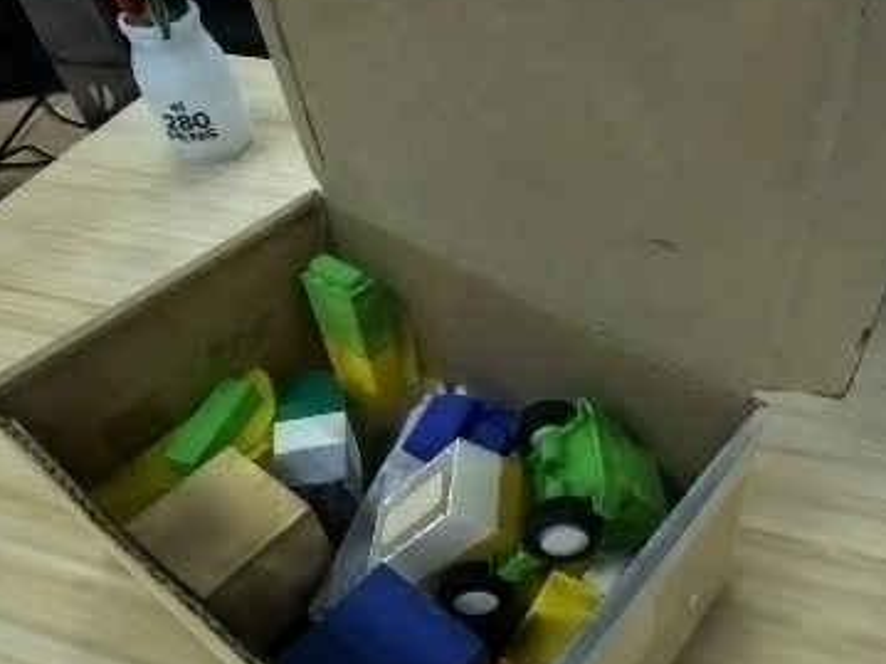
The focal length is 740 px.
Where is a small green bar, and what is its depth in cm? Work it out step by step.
Location: (223, 408)
Opposite edges: (177, 474), (250, 382)
Size in pixels = sqrt((250 - 177)**2 + (474 - 382)**2) = 117 px
True size ~ 5.0 cm
Distance = focal length * true size / size in pixels = 740 * 5.0 / 117 = 31.6 cm
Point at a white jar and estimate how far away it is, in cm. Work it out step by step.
Location: (198, 134)
Opposite edges: (145, 101), (226, 61)
Size in pixels = sqrt((226 - 145)**2 + (101 - 61)**2) = 90 px
True size ~ 6.3 cm
Distance = focal length * true size / size in pixels = 740 * 6.3 / 90 = 51.8 cm
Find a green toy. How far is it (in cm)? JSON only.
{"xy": [591, 509], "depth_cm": 25.2}
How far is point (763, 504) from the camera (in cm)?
34.8
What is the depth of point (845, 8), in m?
0.15
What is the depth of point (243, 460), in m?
0.30
